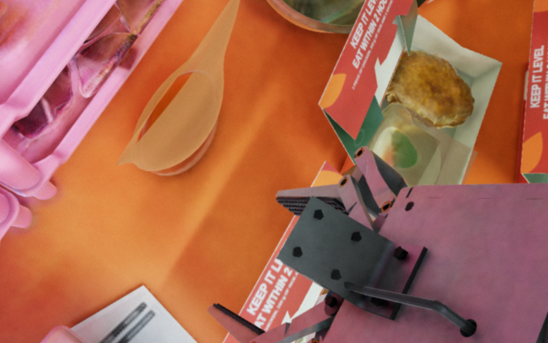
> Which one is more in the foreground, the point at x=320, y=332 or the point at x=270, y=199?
The point at x=320, y=332
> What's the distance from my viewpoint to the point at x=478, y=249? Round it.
0.16 m
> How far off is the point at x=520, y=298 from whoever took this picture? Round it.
0.14 m
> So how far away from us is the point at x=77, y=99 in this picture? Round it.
0.46 m
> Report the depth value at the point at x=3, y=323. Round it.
0.43 m
